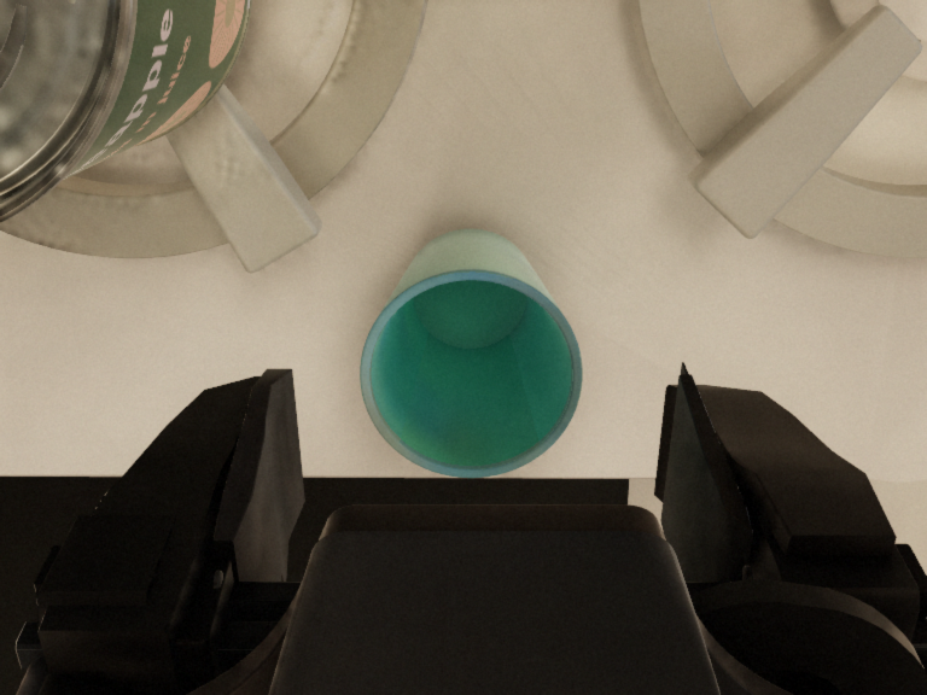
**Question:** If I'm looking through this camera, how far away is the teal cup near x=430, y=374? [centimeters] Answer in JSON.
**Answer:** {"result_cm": 22.4}

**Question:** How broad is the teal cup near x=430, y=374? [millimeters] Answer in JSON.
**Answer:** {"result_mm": 40}

